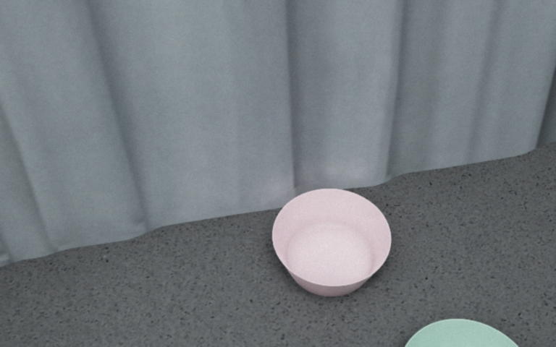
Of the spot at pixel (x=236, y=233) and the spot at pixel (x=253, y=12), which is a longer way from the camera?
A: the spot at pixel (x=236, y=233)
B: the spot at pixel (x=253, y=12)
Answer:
A: the spot at pixel (x=236, y=233)
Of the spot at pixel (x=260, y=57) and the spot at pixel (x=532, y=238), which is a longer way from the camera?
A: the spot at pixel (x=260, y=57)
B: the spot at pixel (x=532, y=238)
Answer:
B: the spot at pixel (x=532, y=238)
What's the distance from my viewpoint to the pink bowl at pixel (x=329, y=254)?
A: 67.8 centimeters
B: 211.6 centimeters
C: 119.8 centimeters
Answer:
A: 67.8 centimeters
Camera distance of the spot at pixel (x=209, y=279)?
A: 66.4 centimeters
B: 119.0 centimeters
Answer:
A: 66.4 centimeters
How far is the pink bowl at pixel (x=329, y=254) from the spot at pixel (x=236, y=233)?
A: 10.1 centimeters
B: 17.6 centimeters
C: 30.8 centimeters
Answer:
A: 10.1 centimeters
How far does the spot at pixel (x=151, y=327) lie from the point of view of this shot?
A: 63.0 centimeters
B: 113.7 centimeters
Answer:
A: 63.0 centimeters
